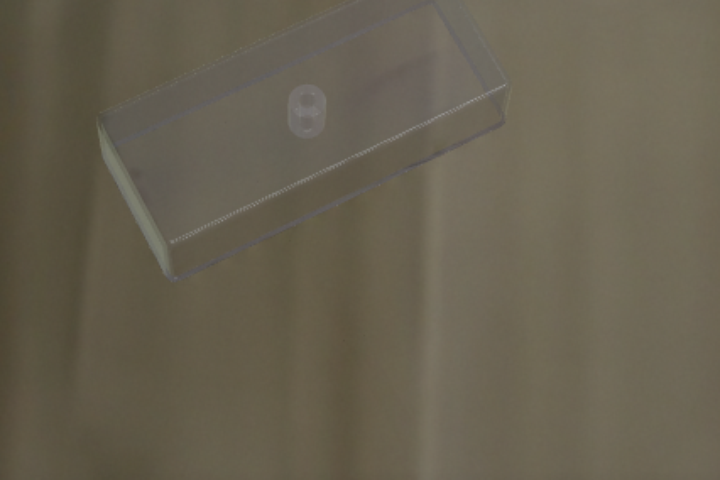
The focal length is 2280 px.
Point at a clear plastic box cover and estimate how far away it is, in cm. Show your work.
Position in the image: (249, 119)
Edge pixels: (127, 203), (483, 32)
Size in pixels = sqrt((483 - 127)^2 + (203 - 32)^2) = 395 px
Actual size: about 9.4 cm
Distance from the camera = focal length * actual size / size in pixels = 2280 * 9.4 / 395 = 54.3 cm
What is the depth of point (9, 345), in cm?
52.8
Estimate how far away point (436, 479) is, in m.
0.524
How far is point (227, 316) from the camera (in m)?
0.535
